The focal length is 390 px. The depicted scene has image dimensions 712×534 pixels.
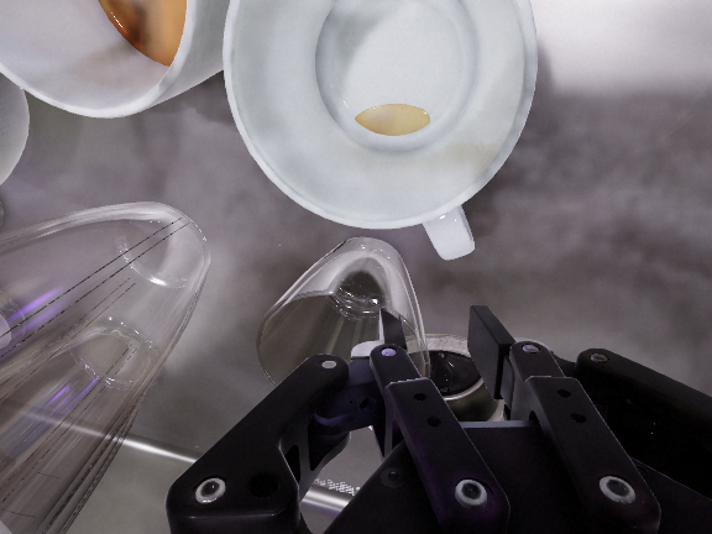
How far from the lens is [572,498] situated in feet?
0.223

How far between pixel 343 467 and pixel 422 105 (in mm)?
278

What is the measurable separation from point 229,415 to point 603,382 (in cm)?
27.9

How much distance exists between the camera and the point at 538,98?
16.7 centimetres

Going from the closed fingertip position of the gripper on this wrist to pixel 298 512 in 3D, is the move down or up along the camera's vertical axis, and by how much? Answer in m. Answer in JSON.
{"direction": "down", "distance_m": 0.019}

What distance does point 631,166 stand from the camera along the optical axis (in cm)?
17.4

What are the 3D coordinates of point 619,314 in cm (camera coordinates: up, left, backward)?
(-2.7, -15.1, -21.5)

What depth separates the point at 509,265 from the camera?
0.698 ft

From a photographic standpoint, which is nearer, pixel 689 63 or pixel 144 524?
pixel 689 63

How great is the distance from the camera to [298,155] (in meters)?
0.149

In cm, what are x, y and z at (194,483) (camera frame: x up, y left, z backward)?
(-4.0, 3.0, -7.4)

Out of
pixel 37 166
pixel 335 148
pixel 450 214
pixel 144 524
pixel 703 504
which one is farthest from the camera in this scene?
pixel 144 524

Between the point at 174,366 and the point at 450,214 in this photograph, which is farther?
the point at 174,366

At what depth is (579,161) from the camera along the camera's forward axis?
0.582 feet

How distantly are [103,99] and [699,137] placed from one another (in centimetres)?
23.9

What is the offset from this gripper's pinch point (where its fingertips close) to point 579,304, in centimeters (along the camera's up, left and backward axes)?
(0.6, -9.5, -5.0)

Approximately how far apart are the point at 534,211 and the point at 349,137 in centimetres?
10.0

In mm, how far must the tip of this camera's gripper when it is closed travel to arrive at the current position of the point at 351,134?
97

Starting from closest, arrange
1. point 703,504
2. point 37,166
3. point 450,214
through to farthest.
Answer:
point 703,504 → point 450,214 → point 37,166

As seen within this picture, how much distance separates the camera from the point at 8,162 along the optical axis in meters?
0.166

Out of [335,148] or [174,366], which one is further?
[174,366]

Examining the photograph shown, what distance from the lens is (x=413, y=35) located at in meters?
0.158

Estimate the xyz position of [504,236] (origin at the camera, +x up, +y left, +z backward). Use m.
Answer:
(0.016, -0.080, -0.204)

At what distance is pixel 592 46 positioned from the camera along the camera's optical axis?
0.503 ft

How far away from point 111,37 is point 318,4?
9.2 cm

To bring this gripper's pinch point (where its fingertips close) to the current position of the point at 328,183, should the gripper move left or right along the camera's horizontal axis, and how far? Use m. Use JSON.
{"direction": "left", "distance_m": 0.043}

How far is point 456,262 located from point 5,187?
10.52 inches
